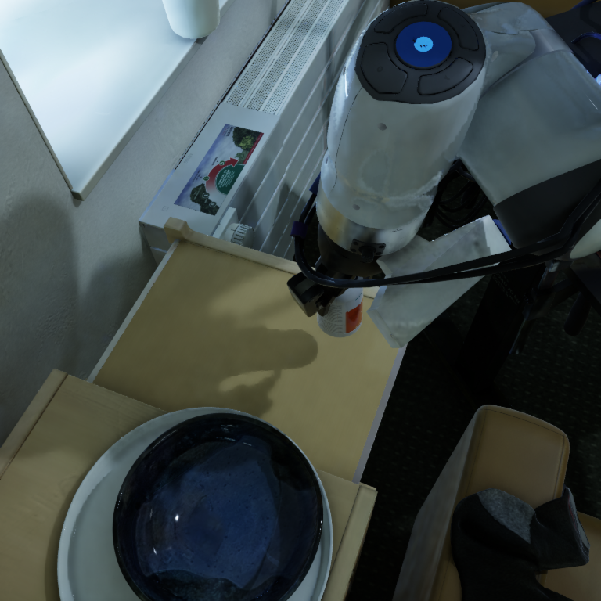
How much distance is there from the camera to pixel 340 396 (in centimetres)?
71.9

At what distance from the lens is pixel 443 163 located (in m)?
0.379

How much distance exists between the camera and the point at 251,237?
39.69 inches

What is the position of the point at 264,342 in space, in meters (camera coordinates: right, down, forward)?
(-0.044, 0.052, 0.761)

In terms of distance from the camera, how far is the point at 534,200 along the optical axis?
1.219 feet

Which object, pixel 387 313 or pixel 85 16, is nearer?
pixel 387 313

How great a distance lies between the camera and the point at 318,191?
47.0 cm

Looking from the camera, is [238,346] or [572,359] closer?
[238,346]

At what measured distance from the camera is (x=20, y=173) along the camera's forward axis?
2.326 ft

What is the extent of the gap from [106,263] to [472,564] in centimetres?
65.5

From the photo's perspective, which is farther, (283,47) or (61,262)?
(283,47)

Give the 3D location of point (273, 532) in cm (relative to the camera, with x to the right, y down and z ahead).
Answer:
(-2.6, 22.3, 58.7)

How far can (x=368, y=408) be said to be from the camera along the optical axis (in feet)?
2.328

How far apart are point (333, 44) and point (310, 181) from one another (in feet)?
0.975

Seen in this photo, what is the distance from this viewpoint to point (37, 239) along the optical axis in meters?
0.770

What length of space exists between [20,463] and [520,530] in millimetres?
519

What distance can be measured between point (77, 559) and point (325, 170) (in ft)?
1.445

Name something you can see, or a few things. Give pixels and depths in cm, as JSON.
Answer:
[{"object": "dark grey socks", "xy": [494, 517], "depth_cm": 61.4}, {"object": "dark blue bowl", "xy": [239, 473], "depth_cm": 61.4}]
